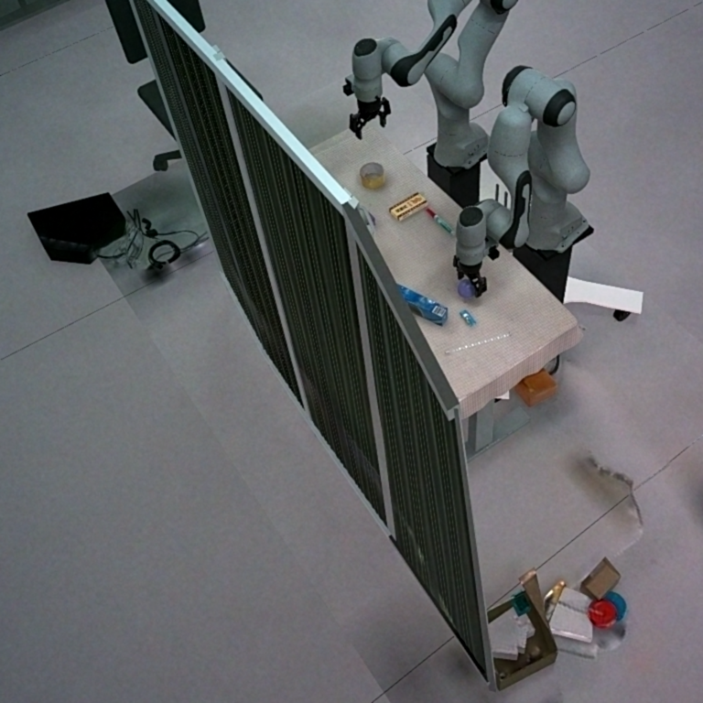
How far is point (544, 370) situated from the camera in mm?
3440

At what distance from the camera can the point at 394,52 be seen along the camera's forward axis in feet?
8.64

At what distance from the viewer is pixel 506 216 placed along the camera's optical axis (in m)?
2.58

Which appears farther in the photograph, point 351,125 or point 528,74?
point 351,125

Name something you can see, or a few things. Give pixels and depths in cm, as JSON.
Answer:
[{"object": "white box", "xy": [571, 619], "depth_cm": 291.5}, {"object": "red short cylinder", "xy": [599, 611], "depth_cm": 290.0}, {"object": "small carton", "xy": [592, 589], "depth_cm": 293.8}, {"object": "black box", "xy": [104, 232], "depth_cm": 406.4}]

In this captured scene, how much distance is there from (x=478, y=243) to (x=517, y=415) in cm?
99.8

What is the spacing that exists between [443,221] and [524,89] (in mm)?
731

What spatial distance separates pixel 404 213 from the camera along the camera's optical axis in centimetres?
307.1

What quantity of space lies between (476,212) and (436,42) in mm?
532

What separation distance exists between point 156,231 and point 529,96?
7.350ft

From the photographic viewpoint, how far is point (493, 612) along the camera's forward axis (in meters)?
2.93

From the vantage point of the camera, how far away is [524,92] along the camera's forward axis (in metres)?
2.37

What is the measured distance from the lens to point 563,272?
120.96 inches

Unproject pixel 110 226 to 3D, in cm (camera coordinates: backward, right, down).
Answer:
(-408.0, -111.5, -57.8)

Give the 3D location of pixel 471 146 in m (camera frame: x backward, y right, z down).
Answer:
(-3.144, 0.429, -0.732)

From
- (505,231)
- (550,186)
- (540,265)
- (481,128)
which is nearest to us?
(505,231)

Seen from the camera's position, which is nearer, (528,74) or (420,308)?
(528,74)

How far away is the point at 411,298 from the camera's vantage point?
9.232 ft
